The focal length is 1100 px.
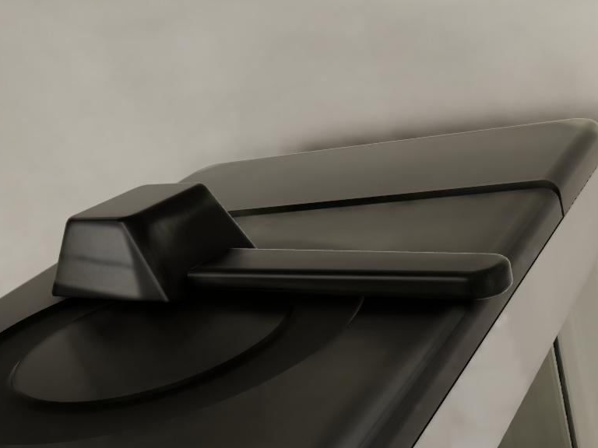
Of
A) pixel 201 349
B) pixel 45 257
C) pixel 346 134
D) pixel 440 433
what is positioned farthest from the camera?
pixel 45 257

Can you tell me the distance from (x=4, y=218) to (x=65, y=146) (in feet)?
0.20

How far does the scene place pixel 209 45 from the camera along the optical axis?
0.48m

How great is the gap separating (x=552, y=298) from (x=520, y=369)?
0.04 meters

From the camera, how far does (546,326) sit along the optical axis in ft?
1.00

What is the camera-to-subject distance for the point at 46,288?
13.82 inches

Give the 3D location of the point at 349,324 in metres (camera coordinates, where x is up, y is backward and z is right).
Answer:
(-0.024, -0.260, 0.012)

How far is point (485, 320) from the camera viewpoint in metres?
0.26

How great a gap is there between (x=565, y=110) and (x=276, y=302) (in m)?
0.19

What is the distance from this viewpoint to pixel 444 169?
366 mm

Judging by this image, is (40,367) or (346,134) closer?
(40,367)

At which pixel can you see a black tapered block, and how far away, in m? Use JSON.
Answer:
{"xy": [121, 249], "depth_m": 0.310}

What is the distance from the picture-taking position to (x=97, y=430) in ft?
0.80

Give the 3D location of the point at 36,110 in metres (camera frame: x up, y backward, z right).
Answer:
(0.055, -0.528, -0.127)

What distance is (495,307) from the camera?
0.27 m

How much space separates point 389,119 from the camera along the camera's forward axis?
45.8 centimetres

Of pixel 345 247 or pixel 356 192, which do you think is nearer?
pixel 345 247

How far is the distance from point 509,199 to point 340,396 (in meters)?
0.12
